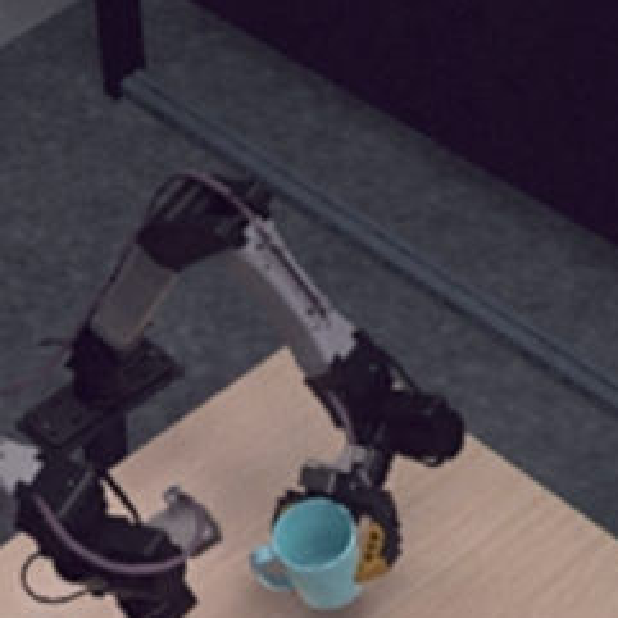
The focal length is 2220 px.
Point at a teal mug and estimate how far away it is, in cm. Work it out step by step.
Pixel: (314, 542)
Edge pixels: (276, 524), (358, 593)
Size in the image = √((358 - 276)² + (593 - 524)²) = 107 px
Actual size ≈ 12.1 cm
Distance = focal length × actual size / size in the image = 2220 × 12.1 / 107 = 251.0 cm
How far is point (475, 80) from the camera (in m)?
3.808
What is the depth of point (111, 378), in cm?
268.1
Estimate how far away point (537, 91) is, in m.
3.671
